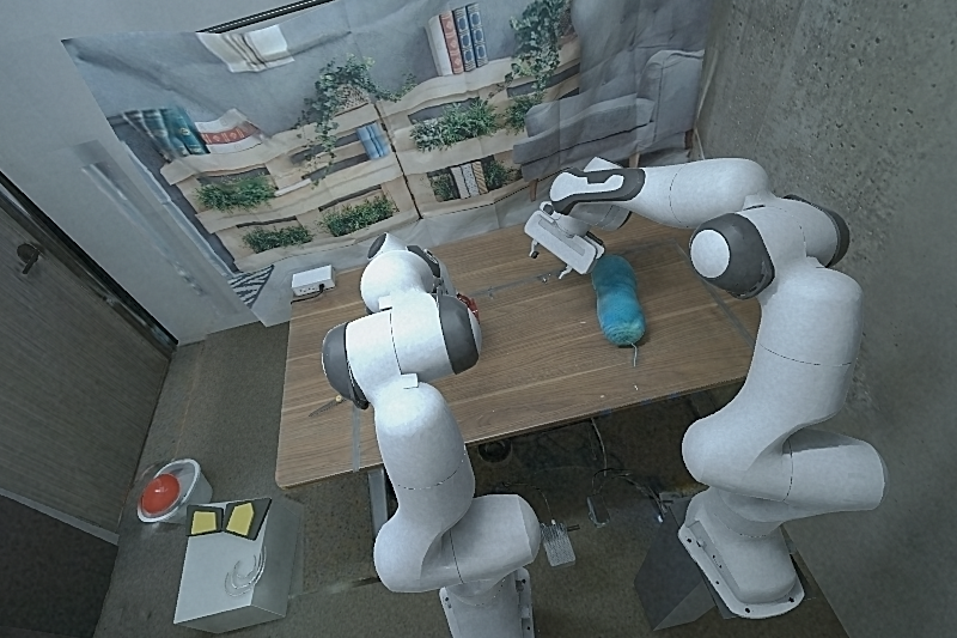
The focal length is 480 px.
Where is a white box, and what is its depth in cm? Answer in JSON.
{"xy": [238, 544], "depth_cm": 174.0}
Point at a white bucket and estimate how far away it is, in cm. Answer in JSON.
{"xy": [181, 475], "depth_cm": 216.1}
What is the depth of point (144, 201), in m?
2.184
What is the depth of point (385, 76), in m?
1.220
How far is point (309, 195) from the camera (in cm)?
145.5
